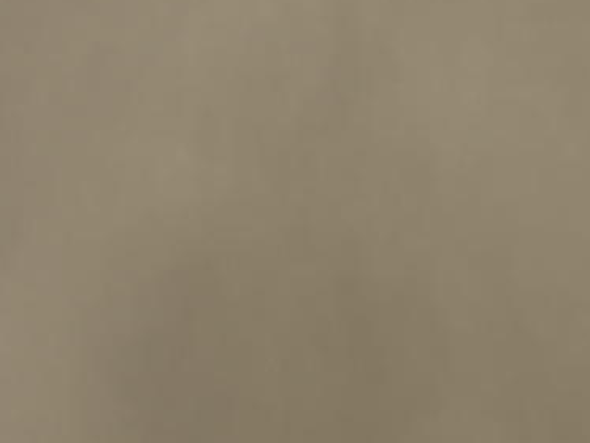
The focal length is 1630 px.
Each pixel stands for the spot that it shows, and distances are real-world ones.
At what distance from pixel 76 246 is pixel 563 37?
37 millimetres

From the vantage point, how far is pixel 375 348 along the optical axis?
0.364 feet

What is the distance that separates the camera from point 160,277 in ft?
0.364

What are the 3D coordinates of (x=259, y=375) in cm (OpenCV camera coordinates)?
(-0.3, 1.1, 11.6)

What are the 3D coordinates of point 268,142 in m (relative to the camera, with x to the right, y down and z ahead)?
(-0.002, -0.005, 0.104)

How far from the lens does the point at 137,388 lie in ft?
0.381

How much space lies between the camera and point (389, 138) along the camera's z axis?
0.101 m

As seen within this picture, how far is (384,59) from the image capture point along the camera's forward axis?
98 millimetres

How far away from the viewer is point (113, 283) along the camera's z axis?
0.111 m

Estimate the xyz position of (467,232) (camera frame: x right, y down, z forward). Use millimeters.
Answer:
(11, 1, 101)

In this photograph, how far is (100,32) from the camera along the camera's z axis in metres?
0.101

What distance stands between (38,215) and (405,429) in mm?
29

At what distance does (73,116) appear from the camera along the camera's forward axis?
0.339ft

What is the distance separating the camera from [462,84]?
0.096m
